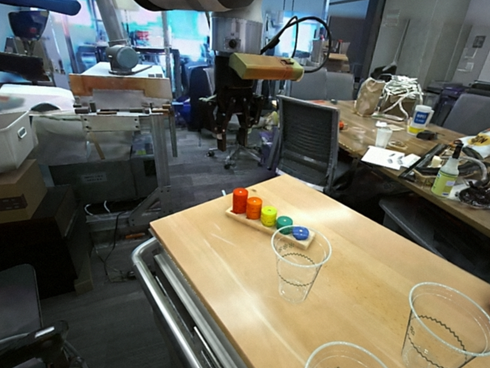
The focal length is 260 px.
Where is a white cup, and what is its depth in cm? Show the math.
Position in the image: (385, 135)
Opposite edges: (378, 147), (386, 126)
Size in pixels = √((386 − 378)² + (147 − 126)²) = 22 px
True size ≈ 13.6 cm
Depth = focal length × true size ÷ size in pixels = 260 × 13.6 ÷ 22 = 160.7 cm
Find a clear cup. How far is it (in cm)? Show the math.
Position in the image: (449, 326)
Opposite edges: (402, 347), (479, 306)
Size in pixels = √((479 − 402)² + (347 − 306)²) = 87 px
True size ≈ 11.3 cm
Depth = focal length × true size ÷ size in pixels = 260 × 11.3 ÷ 87 = 33.8 cm
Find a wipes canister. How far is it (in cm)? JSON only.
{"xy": [419, 114], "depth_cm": 196.7}
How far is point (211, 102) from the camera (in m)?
0.45
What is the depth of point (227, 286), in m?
0.46
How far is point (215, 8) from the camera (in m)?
0.34
